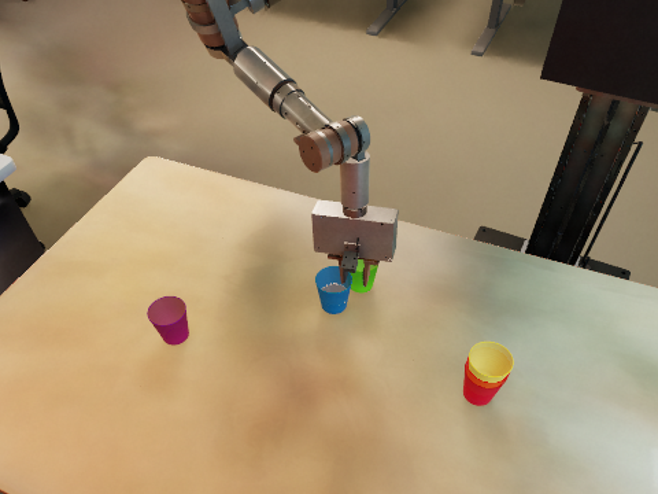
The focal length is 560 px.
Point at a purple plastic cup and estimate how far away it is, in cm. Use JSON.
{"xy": [170, 321], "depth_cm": 115.6}
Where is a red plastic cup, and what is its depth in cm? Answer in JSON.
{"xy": [473, 397], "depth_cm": 101.1}
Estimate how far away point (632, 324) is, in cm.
114.3
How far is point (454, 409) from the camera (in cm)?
103.3
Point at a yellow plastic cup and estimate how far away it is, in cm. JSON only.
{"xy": [501, 362], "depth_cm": 99.6}
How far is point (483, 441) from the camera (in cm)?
99.3
